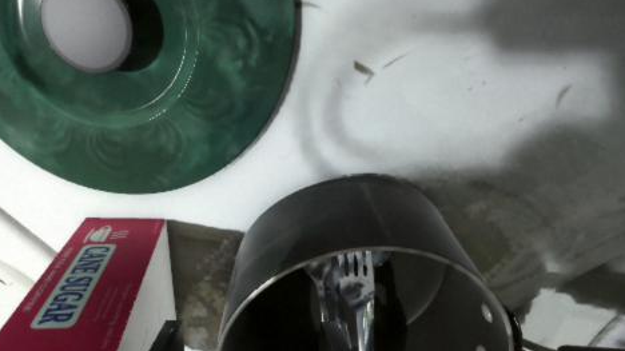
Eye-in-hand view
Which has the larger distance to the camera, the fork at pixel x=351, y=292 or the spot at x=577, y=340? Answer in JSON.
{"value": "spot at x=577, y=340"}
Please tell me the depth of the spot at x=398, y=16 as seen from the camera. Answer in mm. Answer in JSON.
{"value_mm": 266}
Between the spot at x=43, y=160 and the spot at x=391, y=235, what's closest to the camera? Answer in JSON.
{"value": "spot at x=391, y=235"}
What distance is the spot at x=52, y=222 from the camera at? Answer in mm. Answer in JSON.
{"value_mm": 289}
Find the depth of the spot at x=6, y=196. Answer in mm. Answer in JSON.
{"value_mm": 275}
